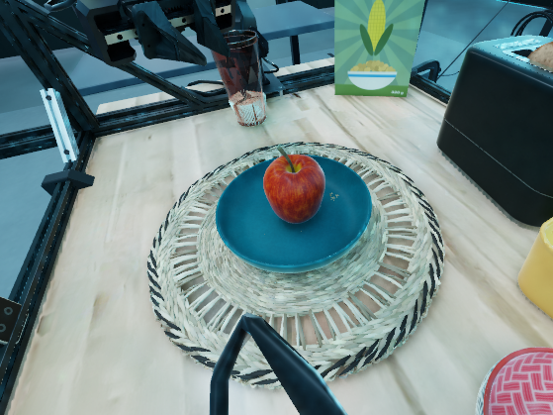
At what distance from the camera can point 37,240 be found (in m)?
0.398

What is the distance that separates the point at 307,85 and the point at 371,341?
23.81 inches

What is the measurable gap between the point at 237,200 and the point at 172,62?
3.312ft

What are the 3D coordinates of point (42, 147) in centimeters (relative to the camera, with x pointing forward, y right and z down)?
(61.3, -45.8, -12.1)

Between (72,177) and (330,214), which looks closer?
(330,214)

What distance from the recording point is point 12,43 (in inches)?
19.51

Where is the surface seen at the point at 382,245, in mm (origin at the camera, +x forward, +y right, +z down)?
(308, 134, 47)

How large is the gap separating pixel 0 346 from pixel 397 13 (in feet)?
2.345

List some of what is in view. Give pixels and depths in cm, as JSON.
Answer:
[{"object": "red apple", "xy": [286, 181], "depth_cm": 28.9}, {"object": "orange red cup", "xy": [240, 89], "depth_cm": 50.8}, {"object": "cereal box", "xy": [387, 30], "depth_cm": 48.7}, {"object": "round woven placemat", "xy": [343, 278], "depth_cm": 29.1}]

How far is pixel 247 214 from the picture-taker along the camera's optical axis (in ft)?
1.231

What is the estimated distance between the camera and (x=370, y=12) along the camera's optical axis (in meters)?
0.478

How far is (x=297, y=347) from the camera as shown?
9.89 inches

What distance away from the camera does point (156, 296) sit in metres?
0.318

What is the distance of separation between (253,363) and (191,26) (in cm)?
41.4

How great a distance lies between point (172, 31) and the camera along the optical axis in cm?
31.5

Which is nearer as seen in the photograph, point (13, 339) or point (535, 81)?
point (535, 81)

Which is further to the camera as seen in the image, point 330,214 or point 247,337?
point 330,214

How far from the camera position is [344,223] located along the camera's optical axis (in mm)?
335
